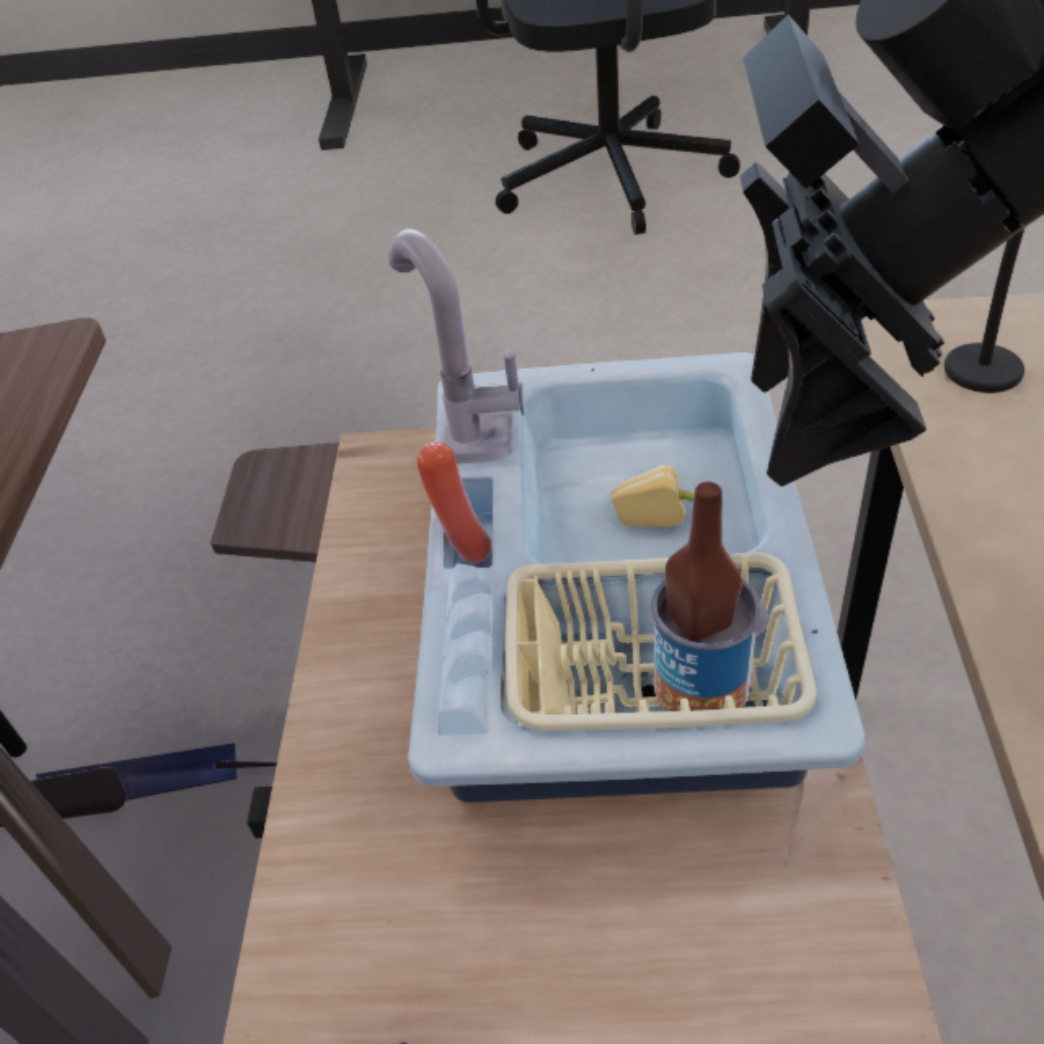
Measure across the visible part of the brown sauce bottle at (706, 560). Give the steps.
Actual span ≈ 3.8 cm
Edges: (665, 564), (730, 559)
Span in pixels = √((730 − 665)² + (564 − 559)²) = 65 px
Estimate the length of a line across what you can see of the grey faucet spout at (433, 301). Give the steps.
Actual span ≈ 12.6 cm
Edges: (404, 230), (472, 393)
Span in pixels = √((472 − 404)² + (393 − 230)²) = 177 px
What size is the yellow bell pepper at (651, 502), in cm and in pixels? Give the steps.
Actual span ≈ 5.4 cm
Edges: (618, 517), (682, 489)
Span in pixels = √((682 − 618)² + (517 − 489)²) = 70 px
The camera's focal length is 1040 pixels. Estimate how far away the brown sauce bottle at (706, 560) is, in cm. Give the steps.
Distance from the camera = focal length × actual span ÷ span in pixels = 1040 × 3.8 ÷ 65 = 60.8 cm
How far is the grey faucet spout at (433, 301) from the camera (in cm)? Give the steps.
Distance from the camera = focal length × actual span ÷ span in pixels = 1040 × 12.6 ÷ 177 = 74.0 cm
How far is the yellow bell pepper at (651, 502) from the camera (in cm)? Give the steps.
Distance from the camera = focal length × actual span ÷ span in pixels = 1040 × 5.4 ÷ 70 = 80.2 cm
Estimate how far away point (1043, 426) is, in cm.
94.2
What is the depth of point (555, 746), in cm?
61.5
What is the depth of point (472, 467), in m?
0.801
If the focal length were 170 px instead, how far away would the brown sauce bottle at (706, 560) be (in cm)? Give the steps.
Distance from the camera = focal length × actual span ÷ span in pixels = 170 × 3.8 ÷ 65 = 9.9 cm
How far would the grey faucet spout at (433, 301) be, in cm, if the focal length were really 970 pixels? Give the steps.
Distance from the camera = focal length × actual span ÷ span in pixels = 970 × 12.6 ÷ 177 = 69.1 cm
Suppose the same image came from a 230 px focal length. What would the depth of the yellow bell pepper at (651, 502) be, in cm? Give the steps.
Distance from the camera = focal length × actual span ÷ span in pixels = 230 × 5.4 ÷ 70 = 17.7 cm
